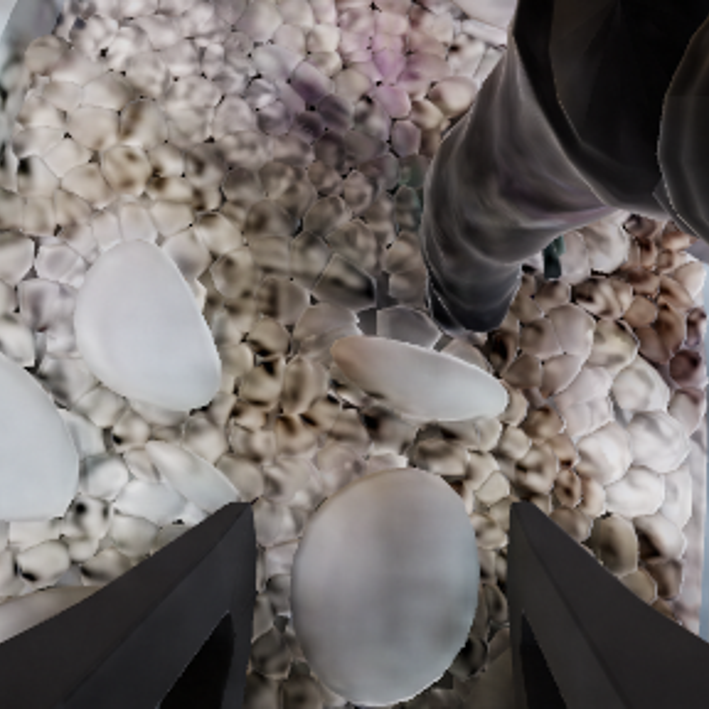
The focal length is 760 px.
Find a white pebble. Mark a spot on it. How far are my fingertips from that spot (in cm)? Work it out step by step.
Where the fingertips would meet: at (382, 539), depth ≈ 10.4 cm
White pebble: at (404, 528), depth ≈ 10.0 cm
Forward = object depth - fingertip depth = 10.0 - 10.4 = -0.4 cm
Right of the fingertips ≈ 0.3 cm
Down from the fingertips ≈ -0.3 cm
Total distance = sqrt(forward^2 + right^2 + down^2) = sqrt((-0.4)^2 + 0.3^2 + (-0.3)^2) = 0.6 cm
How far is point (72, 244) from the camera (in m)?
0.115
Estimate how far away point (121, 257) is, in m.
0.108
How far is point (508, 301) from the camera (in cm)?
11.2
